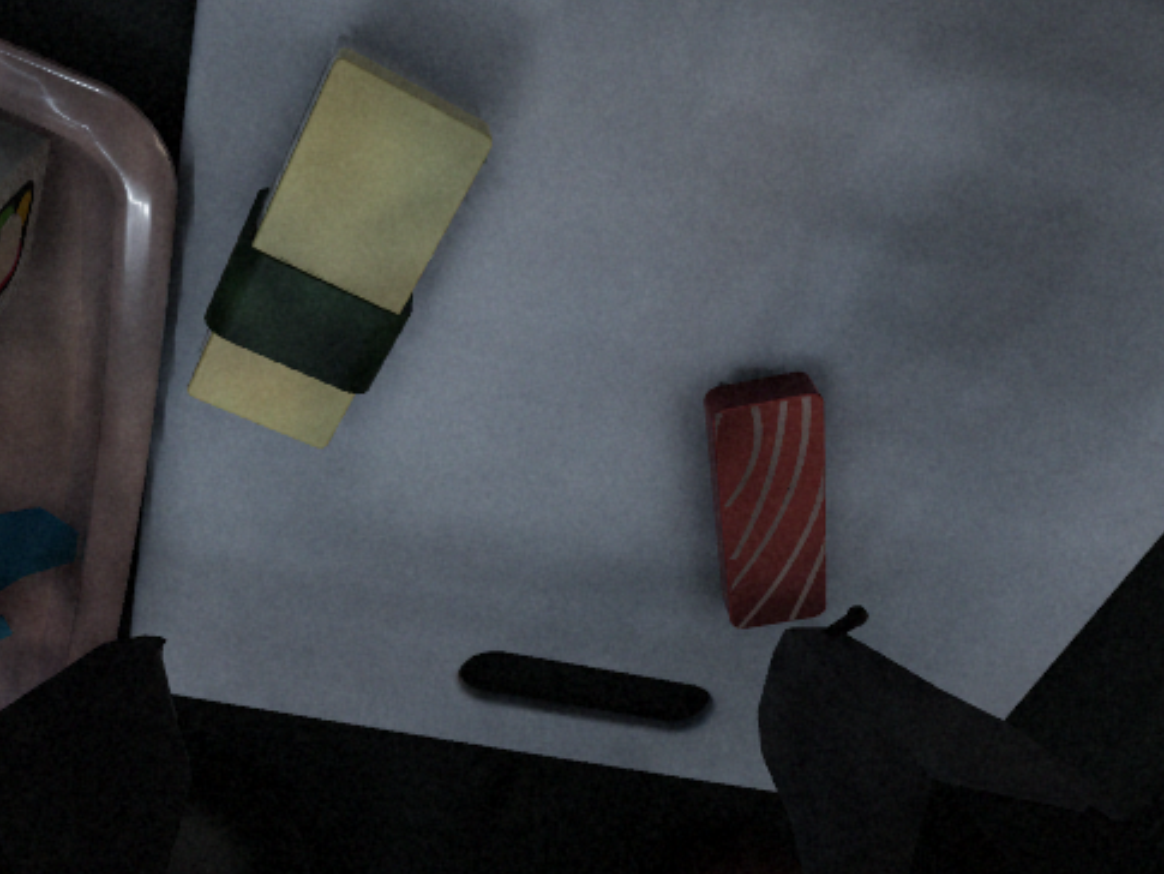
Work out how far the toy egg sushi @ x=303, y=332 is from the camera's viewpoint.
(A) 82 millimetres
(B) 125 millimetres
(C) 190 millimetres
C
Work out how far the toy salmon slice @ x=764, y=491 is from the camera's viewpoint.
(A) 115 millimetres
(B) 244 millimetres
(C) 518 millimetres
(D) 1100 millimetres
B
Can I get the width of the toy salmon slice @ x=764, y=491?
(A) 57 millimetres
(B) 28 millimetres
B
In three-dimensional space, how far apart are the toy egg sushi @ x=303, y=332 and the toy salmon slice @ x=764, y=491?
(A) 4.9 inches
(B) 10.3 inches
A
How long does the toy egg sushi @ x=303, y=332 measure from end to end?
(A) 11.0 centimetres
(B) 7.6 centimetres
B
